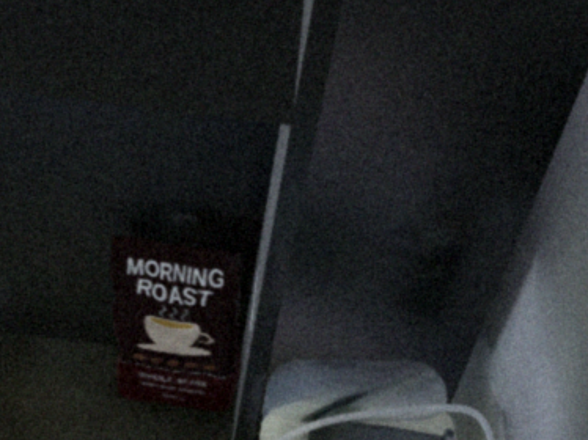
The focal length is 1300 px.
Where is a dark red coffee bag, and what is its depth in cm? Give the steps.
Position in the image: (170, 340)
Opposite edges: (113, 323), (238, 323)
Apparent size = 238 - 113 = 125 px
True size ≈ 12.9 cm
Distance = focal length × true size / apparent size = 1300 × 12.9 / 125 = 134.2 cm
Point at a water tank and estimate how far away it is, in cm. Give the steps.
Position in the image: (302, 374)
Opposite edges: (265, 391), (429, 367)
Apparent size = √((429 - 265)² + (391 - 367)²) = 166 px
True size ≈ 16.4 cm
Distance = focal length × true size / apparent size = 1300 × 16.4 / 166 = 128.4 cm
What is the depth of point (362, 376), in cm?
124.4
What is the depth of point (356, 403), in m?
1.22
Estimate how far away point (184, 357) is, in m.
1.35
